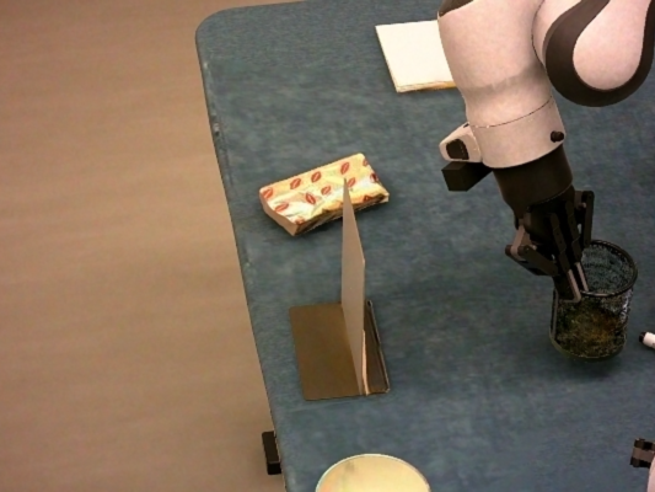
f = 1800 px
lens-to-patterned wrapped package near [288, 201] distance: 212 cm.
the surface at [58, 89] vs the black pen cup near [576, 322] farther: The surface at [58, 89].
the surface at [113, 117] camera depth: 352 cm.
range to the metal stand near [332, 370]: 195 cm.
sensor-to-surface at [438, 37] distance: 242 cm.
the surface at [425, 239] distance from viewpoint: 212 cm.
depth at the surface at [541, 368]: 196 cm.
